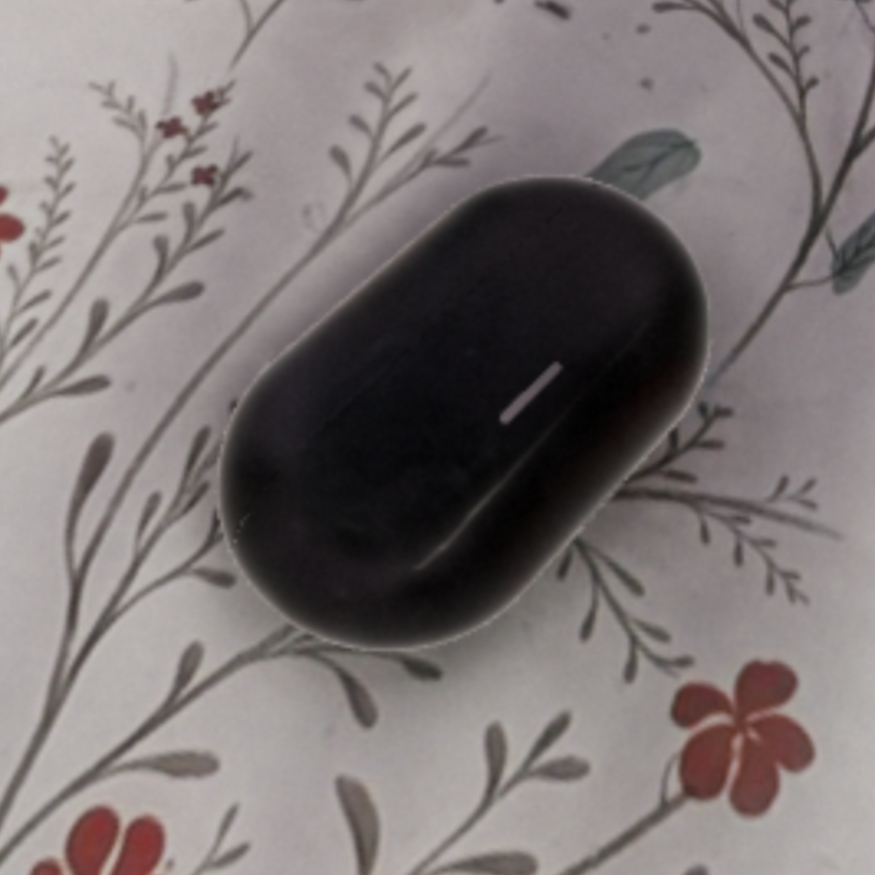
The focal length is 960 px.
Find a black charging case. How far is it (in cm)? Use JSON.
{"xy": [547, 373], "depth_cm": 10.5}
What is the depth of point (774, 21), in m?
0.162
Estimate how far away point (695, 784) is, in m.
0.114
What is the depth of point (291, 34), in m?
0.150
